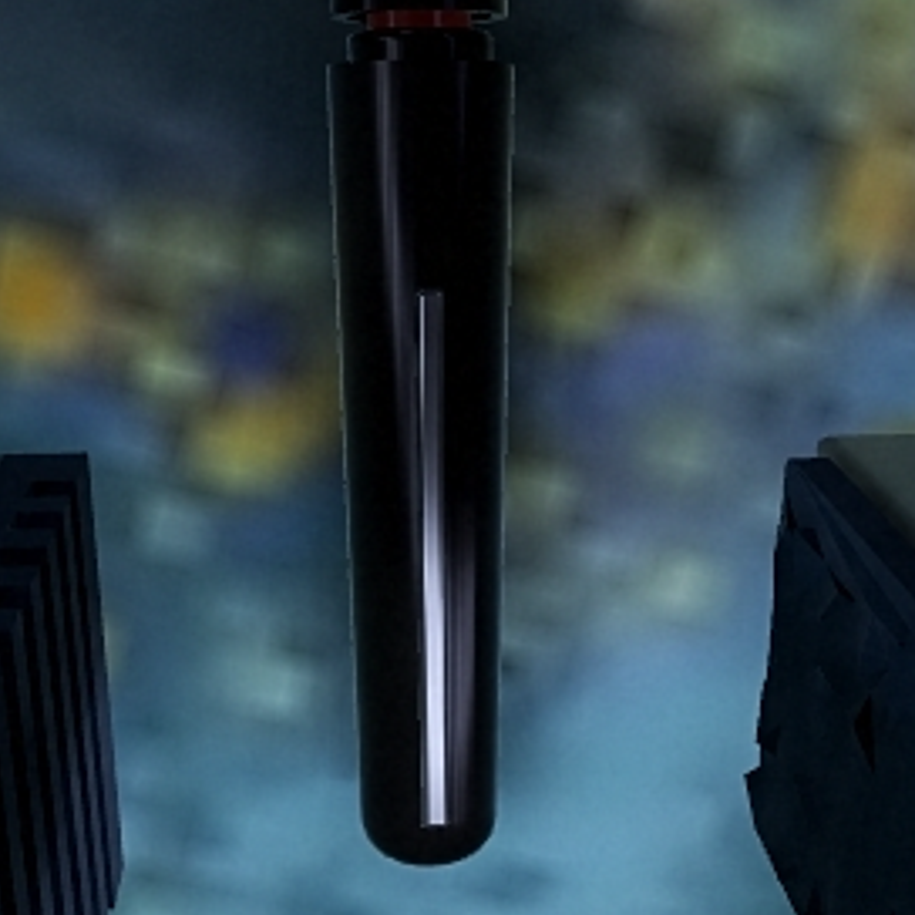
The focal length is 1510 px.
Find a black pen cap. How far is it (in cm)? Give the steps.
Pixel: (405, 216)
Edges: (420, 60), (420, 867)
Size in the image = 867 - 60 = 807 px
True size: about 5.5 cm
Depth = focal length * true size / size in the image = 1510 * 5.5 / 807 = 10.3 cm
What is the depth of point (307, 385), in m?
0.111
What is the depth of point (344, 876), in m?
0.120
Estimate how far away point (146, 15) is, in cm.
10.4
